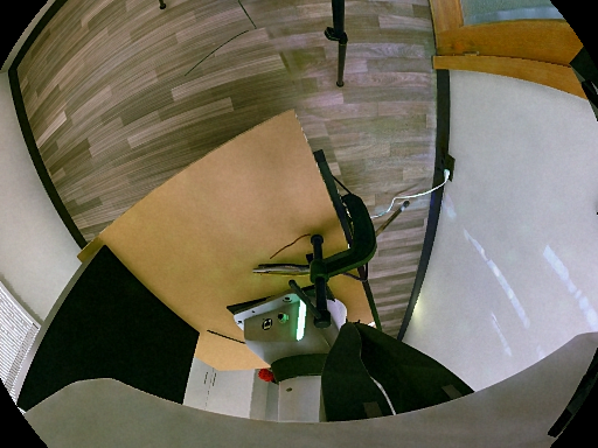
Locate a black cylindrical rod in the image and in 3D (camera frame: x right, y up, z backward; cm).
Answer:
(324, 322), at (2.4, -9.2, -20.3)

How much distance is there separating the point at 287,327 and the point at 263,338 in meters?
0.052

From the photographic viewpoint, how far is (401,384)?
68 millimetres

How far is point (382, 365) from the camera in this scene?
91mm

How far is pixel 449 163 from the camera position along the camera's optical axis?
0.886 metres

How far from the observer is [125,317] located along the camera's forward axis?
0.316 m

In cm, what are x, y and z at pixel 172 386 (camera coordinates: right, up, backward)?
(-25.7, -33.1, -33.9)

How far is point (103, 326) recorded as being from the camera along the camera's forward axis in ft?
0.867

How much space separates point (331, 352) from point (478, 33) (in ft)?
3.122

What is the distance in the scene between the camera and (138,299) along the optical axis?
36.2 centimetres

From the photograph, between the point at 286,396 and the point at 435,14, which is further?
the point at 435,14

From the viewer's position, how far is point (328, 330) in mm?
345

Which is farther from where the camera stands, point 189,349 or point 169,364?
point 189,349

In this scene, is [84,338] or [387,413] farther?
[84,338]

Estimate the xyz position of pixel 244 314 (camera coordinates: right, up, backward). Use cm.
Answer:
(-10.4, -17.3, -41.1)

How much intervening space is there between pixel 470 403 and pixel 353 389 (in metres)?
0.038

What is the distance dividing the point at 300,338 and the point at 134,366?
1.021 feet

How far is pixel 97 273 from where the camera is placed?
29.1 cm
